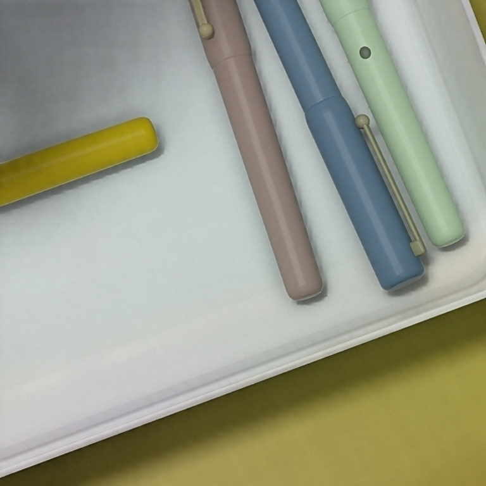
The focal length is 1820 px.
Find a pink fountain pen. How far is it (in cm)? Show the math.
Location: (284, 242)
Edge pixels: (230, 58), (309, 297)
Size in pixels = sqrt((309 - 230)^2 + (297 - 58)^2) = 252 px
Actual size: about 7.9 cm
Depth = focal length * actual size / size in pixels = 1820 * 7.9 / 252 = 57.1 cm
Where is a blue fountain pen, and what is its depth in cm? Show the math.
Location: (296, 49)
Edge pixels: (278, 56), (315, 40)
Size in pixels = sqrt((315 - 278)^2 + (56 - 40)^2) = 40 px
Actual size: about 1.3 cm
Depth = focal length * actual size / size in pixels = 1820 * 1.3 / 40 = 59.1 cm
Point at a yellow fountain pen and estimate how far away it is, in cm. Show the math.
Location: (22, 174)
Edge pixels: (67, 140), (81, 177)
Size in pixels = sqrt((81 - 67)^2 + (177 - 140)^2) = 40 px
Actual size: about 1.2 cm
Depth = focal length * actual size / size in pixels = 1820 * 1.2 / 40 = 54.6 cm
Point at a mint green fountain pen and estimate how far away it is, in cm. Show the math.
Location: (443, 227)
Edge pixels: (349, 14), (452, 244)
Size in pixels = sqrt((452 - 349)^2 + (244 - 14)^2) = 252 px
Actual size: about 7.9 cm
Depth = focal length * actual size / size in pixels = 1820 * 7.9 / 252 = 57.1 cm
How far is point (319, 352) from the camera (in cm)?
51.9
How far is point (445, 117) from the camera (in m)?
0.58
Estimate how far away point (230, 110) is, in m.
0.57
